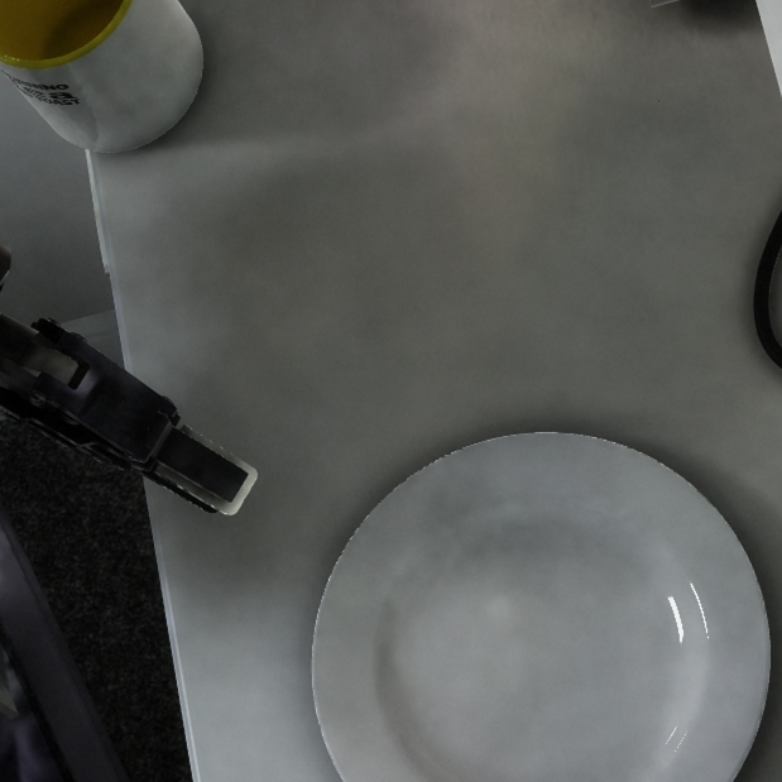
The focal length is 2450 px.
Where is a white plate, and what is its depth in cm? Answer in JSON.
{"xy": [529, 720], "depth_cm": 100.3}
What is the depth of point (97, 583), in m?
2.049
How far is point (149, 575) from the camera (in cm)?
203.9
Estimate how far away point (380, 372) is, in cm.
106.7
